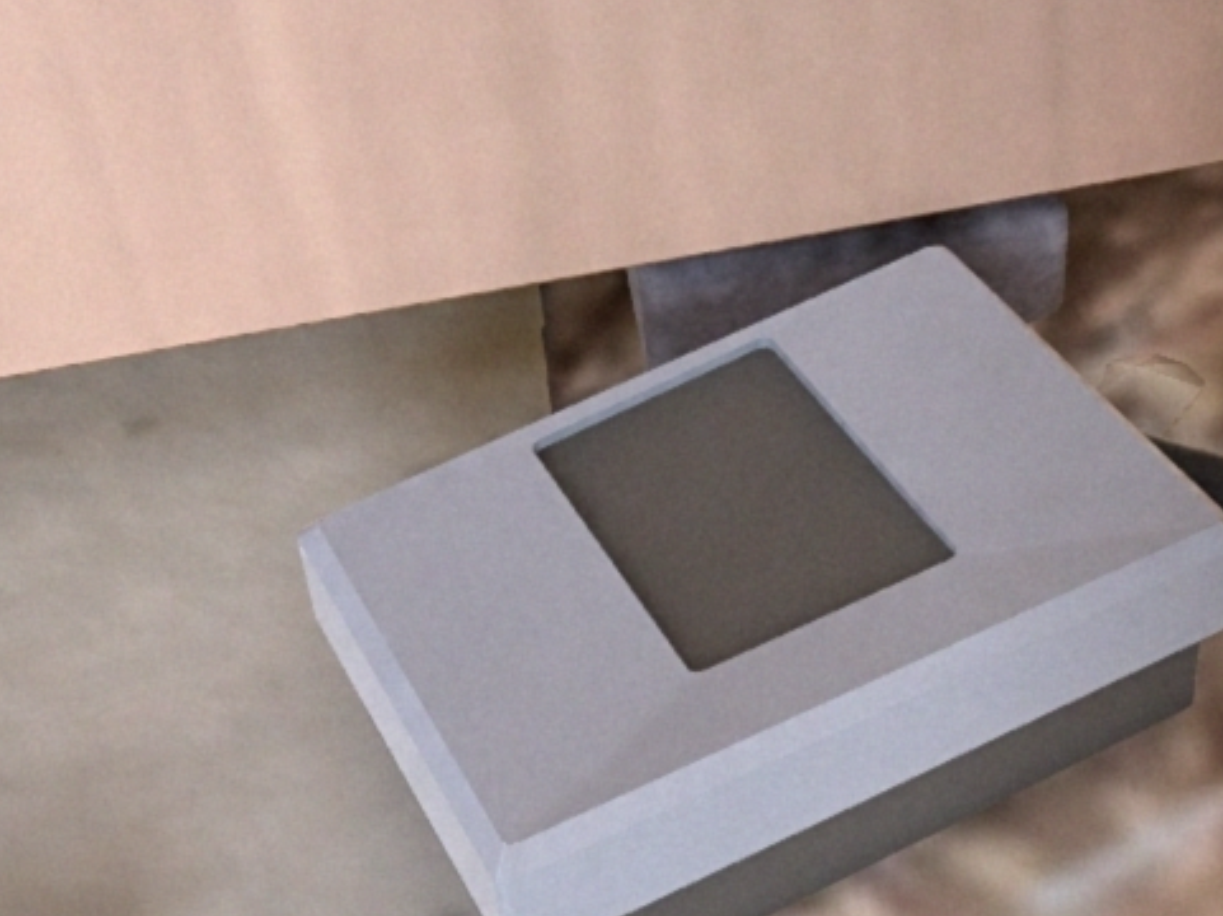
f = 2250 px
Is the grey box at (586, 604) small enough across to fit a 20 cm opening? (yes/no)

yes

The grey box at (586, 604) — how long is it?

12.5 cm

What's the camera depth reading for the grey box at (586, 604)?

33.2 cm

